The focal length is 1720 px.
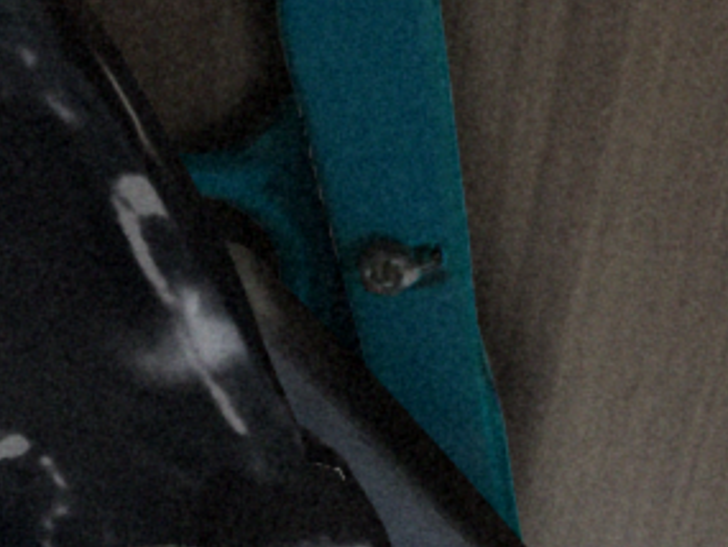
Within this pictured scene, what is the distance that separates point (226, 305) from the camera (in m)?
0.177

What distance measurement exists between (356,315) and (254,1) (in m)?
0.039

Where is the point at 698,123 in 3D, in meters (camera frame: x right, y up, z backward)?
(0.040, 0.018, -0.207)

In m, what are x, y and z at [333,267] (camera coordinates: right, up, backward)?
(-0.004, 0.001, -0.208)

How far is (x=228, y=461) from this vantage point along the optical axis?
0.620 feet

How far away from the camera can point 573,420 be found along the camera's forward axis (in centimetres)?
23.1

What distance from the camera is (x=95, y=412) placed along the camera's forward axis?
0.606ft

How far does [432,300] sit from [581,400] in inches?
1.39

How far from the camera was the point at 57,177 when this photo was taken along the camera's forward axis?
0.168 metres

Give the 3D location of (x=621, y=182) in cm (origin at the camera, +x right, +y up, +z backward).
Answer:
(3.2, 1.1, -21.1)

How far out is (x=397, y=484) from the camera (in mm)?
204

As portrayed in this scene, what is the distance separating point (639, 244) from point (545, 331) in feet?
0.056

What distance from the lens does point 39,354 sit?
17.9 centimetres

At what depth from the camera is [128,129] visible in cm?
16.4

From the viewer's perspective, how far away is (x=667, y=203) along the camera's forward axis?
0.213 meters
